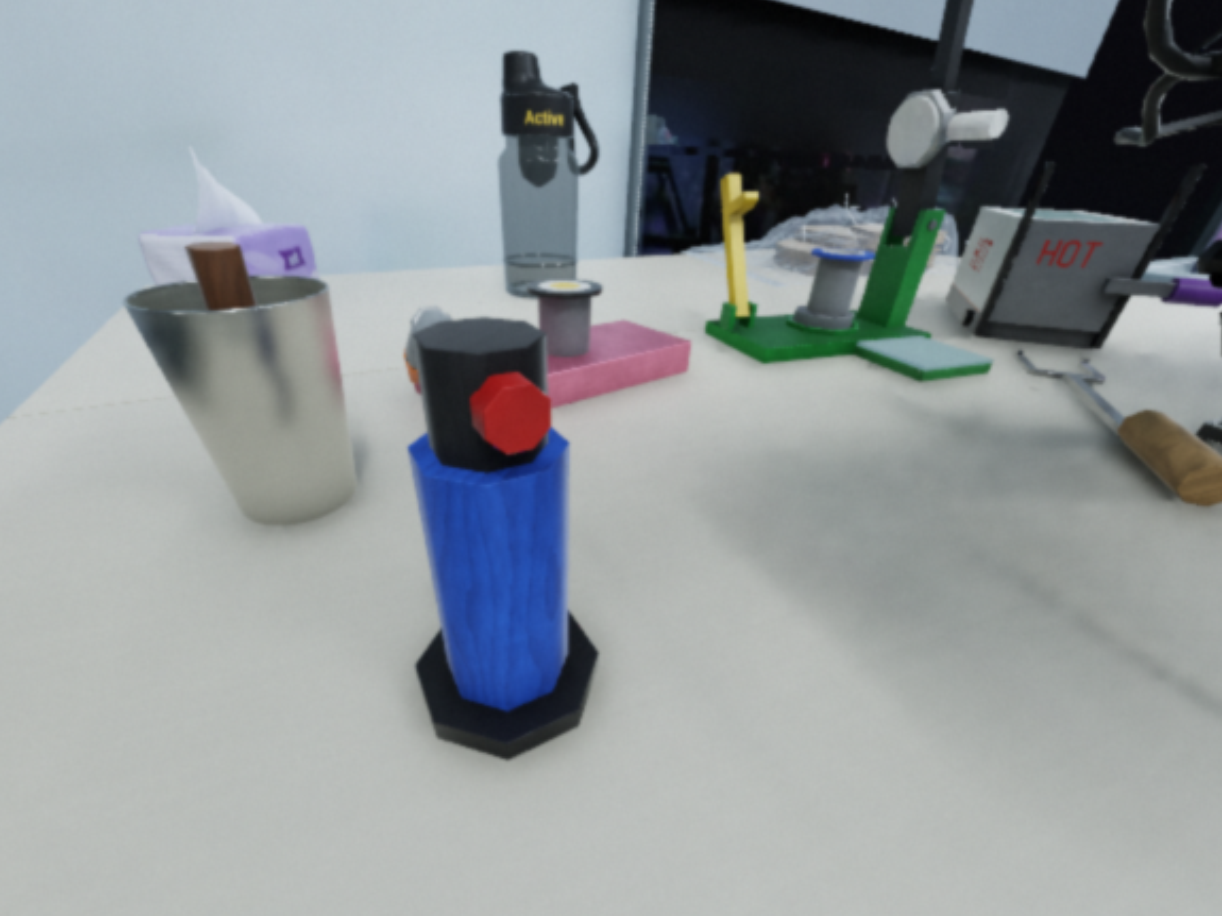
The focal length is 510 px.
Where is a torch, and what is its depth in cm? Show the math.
Position in the image: (515, 587)
Edge pixels: (423, 534), (569, 529)
Apparent span = sqrt((569 - 423)**2 + (534 - 529)**2) = 146 px
Real span ~ 3.1 cm
Distance from the camera = focal length * real span / apparent span = 510 * 3.1 / 146 = 10.8 cm
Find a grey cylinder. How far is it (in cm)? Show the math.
Position in the image: (564, 296)
Edge pixels: (565, 278), (565, 356)
Apparent span = 356 - 278 = 78 px
Real span ~ 4.7 cm
Distance from the camera = focal length * real span / apparent span = 510 * 4.7 / 78 = 30.7 cm
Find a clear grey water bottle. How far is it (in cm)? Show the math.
Position in the image: (528, 183)
Edge pixels: (502, 216), (578, 216)
Apparent span = 578 - 502 = 76 px
Real span ~ 7.7 cm
Distance from the camera = focal length * real span / apparent span = 510 * 7.7 / 76 = 51.7 cm
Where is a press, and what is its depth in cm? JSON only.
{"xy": [891, 343], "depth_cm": 38.8}
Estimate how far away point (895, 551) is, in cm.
19.3
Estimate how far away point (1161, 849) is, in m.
0.11
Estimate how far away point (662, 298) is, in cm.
56.1
